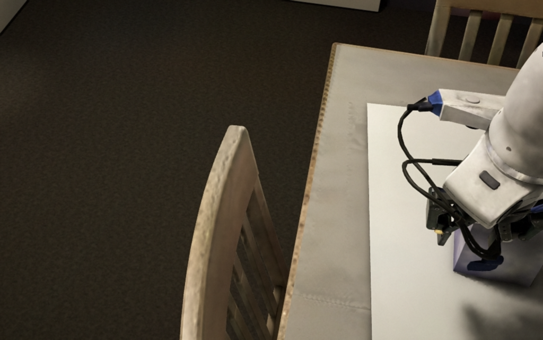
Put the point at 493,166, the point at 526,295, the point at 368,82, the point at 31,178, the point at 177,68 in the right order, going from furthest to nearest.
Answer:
the point at 177,68, the point at 31,178, the point at 368,82, the point at 526,295, the point at 493,166

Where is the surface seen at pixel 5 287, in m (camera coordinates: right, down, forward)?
(-0.719, 0.315, 1.755)

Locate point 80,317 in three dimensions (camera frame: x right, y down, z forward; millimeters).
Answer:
(-500, 386, 1702)

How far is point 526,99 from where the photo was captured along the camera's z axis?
22.13 inches

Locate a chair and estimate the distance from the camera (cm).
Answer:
[203, 285], 74.5 cm

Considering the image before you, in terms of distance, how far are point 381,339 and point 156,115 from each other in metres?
1.586

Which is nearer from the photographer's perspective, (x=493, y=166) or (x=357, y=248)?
(x=493, y=166)

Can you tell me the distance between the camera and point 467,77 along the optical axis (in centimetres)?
126.1

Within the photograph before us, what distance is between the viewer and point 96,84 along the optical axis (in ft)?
7.792

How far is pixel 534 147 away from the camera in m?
0.586

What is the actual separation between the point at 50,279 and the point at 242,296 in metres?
1.002

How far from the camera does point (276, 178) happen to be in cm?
209.3

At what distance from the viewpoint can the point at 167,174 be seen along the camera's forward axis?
2.079 meters

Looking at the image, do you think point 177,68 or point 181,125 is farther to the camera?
point 177,68

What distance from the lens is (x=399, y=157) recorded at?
108.5 centimetres

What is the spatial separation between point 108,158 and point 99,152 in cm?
4.0

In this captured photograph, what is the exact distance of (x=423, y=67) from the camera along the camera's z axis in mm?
1276

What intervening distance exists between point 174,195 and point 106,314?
44.9cm
